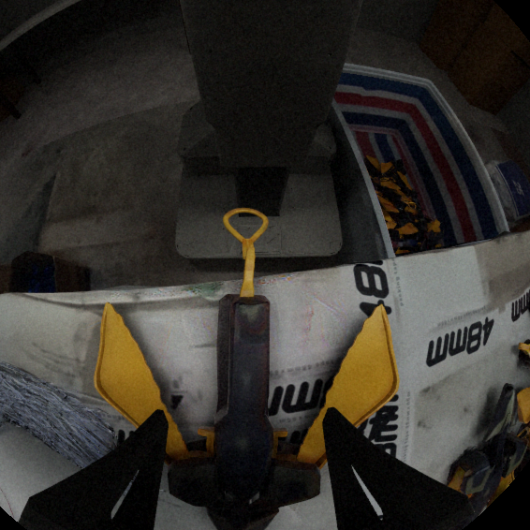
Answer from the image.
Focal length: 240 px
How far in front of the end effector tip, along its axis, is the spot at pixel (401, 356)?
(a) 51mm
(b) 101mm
a
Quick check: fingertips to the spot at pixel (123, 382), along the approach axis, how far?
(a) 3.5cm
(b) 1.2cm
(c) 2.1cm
a
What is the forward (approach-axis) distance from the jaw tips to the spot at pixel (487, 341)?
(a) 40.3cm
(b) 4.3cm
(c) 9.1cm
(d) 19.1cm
b
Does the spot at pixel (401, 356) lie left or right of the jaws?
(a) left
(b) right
b
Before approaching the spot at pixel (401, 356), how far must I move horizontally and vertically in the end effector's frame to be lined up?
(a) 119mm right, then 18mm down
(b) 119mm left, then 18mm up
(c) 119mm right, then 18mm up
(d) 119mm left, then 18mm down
a
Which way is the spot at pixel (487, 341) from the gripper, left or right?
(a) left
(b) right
b
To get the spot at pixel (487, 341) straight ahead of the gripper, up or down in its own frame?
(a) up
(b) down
b
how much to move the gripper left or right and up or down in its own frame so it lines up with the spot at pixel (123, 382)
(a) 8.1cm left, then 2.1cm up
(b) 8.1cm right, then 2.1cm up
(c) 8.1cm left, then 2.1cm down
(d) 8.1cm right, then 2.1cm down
c
